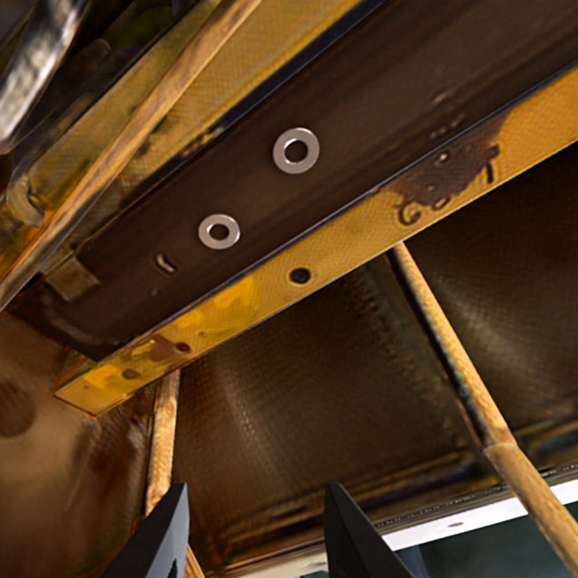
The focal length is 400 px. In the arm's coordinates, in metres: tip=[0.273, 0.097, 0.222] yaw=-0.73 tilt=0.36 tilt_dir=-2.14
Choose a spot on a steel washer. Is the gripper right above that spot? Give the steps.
Steel washer: at (232, 228)
Spot straight below the gripper: (237, 195)
Error right in the image ≈ -0.005 m
Error up in the image ≈ -0.019 m
Image right, in the arm's axes = (cos(yaw), sin(yaw)) = (cos(-0.73), sin(-0.73)) = (0.745, -0.667)
Image up, in the arm's axes = (-sin(yaw), cos(yaw)) = (0.667, 0.745)
Move = error right * image right + error up * image up = -0.005 * (0.745, -0.667) + (-0.019) * (0.667, 0.745) = (-0.016, -0.011) m
Goal = tip + move = (0.273, 0.097) + (-0.016, -0.011) = (0.257, 0.086) m
Length of the move = sqrt((-0.016)^2 + (-0.011)^2) = 0.019 m
Lined up (within 0.02 m)? 0.019 < 0.02, so yes
